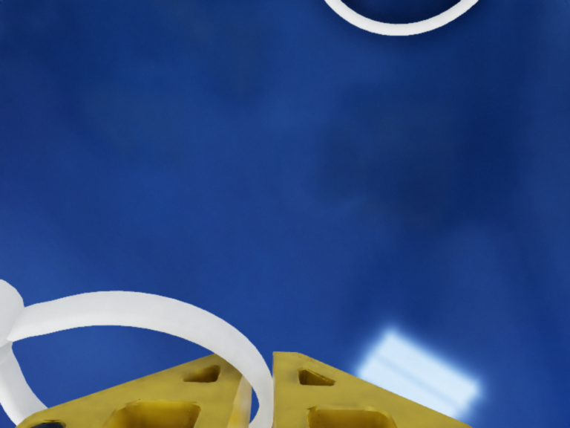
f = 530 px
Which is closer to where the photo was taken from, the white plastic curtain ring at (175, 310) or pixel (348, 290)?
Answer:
I'd say the white plastic curtain ring at (175, 310).
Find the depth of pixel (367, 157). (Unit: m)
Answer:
Roughly 0.139 m from the viewpoint.
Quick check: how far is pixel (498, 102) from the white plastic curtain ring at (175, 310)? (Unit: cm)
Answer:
Roughly 9.3 cm.
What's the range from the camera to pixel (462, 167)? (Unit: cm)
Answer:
The camera is 13.3 cm from pixel (462, 167).
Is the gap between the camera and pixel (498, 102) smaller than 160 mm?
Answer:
yes
